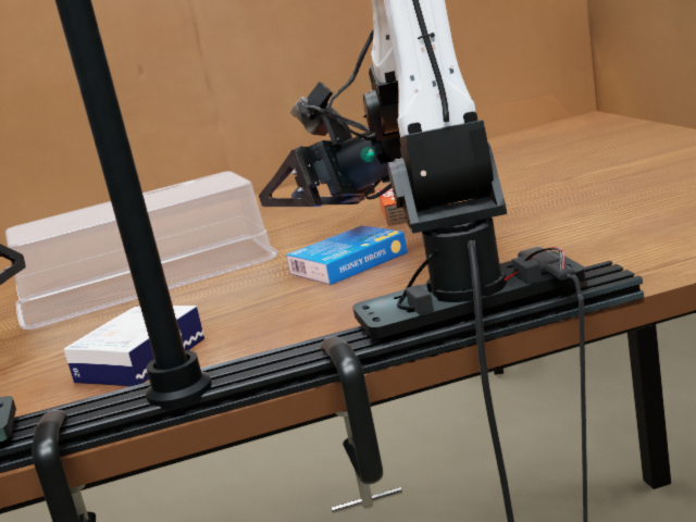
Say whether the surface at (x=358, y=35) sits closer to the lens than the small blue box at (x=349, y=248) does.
Nope

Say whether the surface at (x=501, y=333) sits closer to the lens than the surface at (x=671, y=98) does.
Yep

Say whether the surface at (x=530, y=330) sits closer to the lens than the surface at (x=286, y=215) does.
Yep

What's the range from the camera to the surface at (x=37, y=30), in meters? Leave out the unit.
1.40

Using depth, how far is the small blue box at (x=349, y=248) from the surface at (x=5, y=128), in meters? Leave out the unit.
0.67

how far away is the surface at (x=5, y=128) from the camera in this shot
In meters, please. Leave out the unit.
1.43

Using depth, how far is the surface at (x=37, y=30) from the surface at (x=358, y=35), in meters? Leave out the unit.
0.49

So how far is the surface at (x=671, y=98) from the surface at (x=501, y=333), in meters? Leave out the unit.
0.79

